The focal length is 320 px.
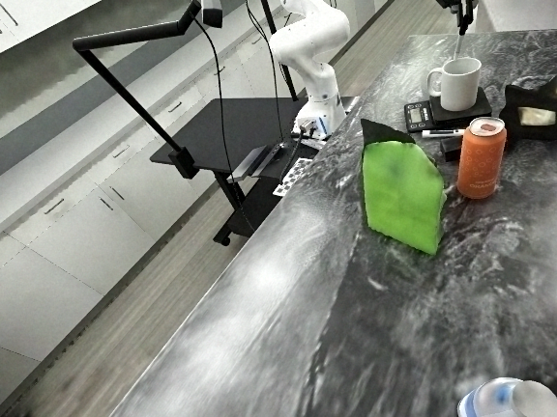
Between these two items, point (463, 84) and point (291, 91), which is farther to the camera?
point (291, 91)

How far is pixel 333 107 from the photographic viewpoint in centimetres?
112.9

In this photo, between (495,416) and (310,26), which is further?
(310,26)

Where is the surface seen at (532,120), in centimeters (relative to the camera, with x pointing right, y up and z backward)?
(53.1, 18.5, -63.7)

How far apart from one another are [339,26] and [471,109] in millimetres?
466

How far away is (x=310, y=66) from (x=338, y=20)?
0.493 ft

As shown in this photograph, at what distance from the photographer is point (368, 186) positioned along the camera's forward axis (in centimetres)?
58.4

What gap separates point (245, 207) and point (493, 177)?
5.003 ft

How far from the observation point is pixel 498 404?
0.27m

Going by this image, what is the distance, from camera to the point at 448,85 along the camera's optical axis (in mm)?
731

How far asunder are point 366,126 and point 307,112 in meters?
0.63

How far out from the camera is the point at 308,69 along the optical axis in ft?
3.36

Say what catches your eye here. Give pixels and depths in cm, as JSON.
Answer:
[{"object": "small black bag", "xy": [535, 106], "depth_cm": 62.0}, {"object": "green bag", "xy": [395, 208], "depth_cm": 56.4}, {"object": "orange drink can", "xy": [475, 147], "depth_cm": 53.0}, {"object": "white mug", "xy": [463, 81], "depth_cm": 70.5}]

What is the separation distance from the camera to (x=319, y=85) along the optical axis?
41.93 inches

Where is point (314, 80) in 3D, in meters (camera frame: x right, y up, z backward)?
(0.123, 0.429, -1.054)

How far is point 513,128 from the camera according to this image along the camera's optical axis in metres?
0.67

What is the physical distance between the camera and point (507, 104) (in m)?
0.64

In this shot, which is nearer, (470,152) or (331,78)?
(470,152)
